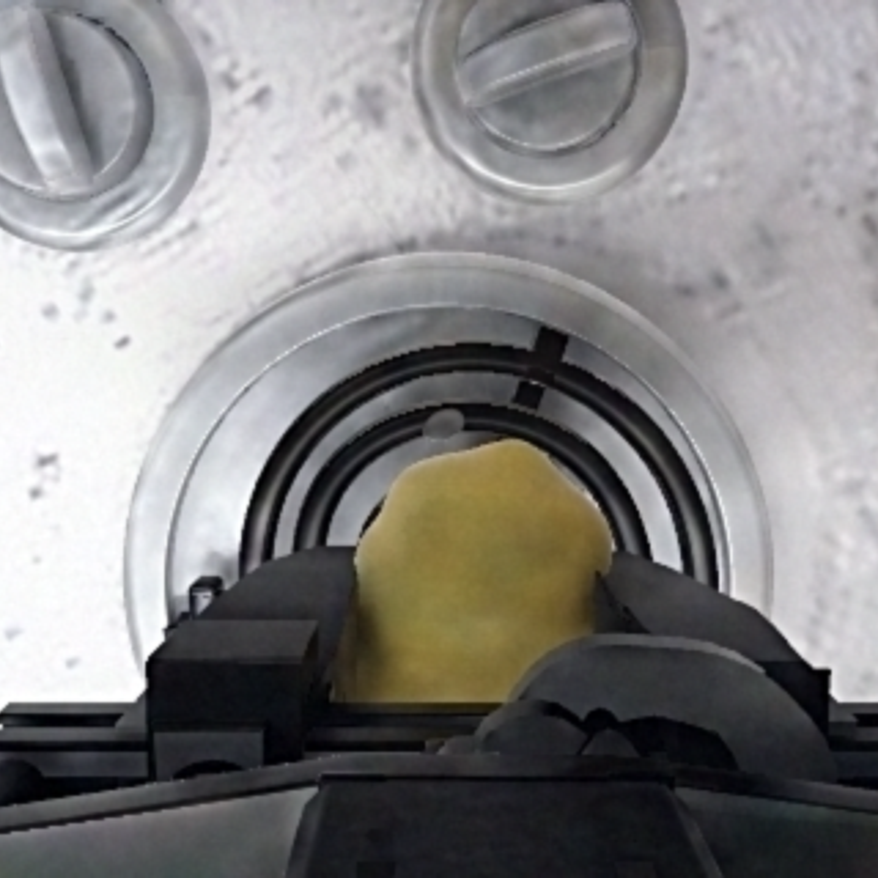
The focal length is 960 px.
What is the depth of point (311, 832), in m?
0.067
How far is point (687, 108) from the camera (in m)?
0.192
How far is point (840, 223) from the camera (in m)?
0.195
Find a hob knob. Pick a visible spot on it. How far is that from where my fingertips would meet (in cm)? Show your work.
Where the fingertips would meet: at (471, 630), depth: about 13.9 cm
Hob knob: at (56, 75), depth: about 17.6 cm
Ahead = object depth - fingertip depth = 17.6 - 13.9 = 3.7 cm
Right of the fingertips: about -7.5 cm
Down from the fingertips: about -9.4 cm
Straight-line distance = sqrt(ahead^2 + right^2 + down^2) = sqrt(3.7^2 + (-7.5)^2 + (-9.4)^2) = 12.6 cm
